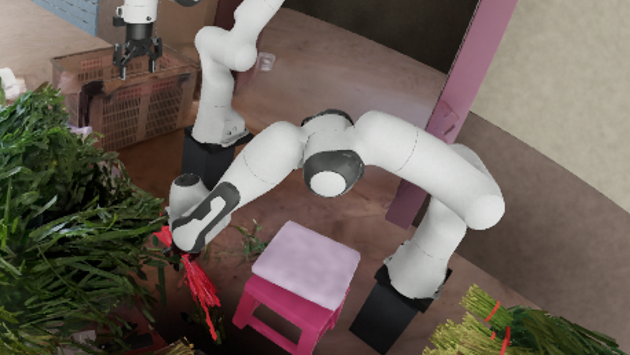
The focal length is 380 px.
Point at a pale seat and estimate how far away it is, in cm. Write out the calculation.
Location: (304, 260)
Edges: (268, 245), (349, 283)
Span in the image = √((349 - 268)² + (283 - 245)²) = 89 px
Physical span ≈ 24.3 cm
Distance from the camera = focal length · physical span / span in the image = 380 · 24.3 / 89 = 103.8 cm
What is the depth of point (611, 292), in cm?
125.2
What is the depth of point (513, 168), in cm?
134.0
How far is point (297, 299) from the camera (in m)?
0.938
